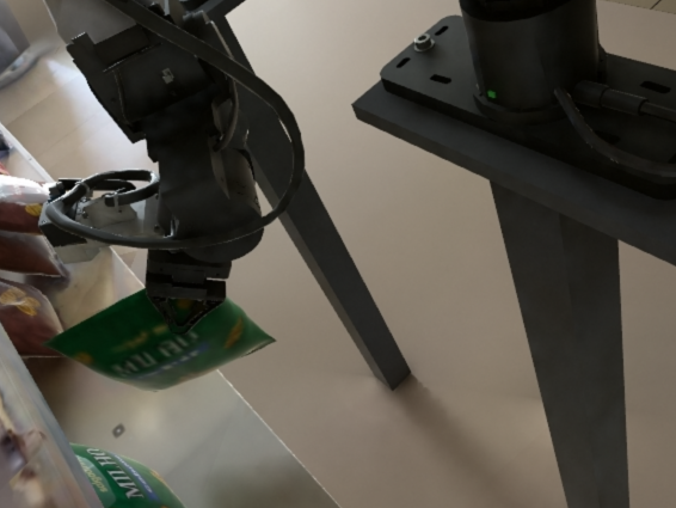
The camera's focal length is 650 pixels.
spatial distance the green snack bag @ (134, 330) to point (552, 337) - 353 millimeters
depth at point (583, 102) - 317 millimeters
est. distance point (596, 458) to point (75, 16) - 561 millimeters
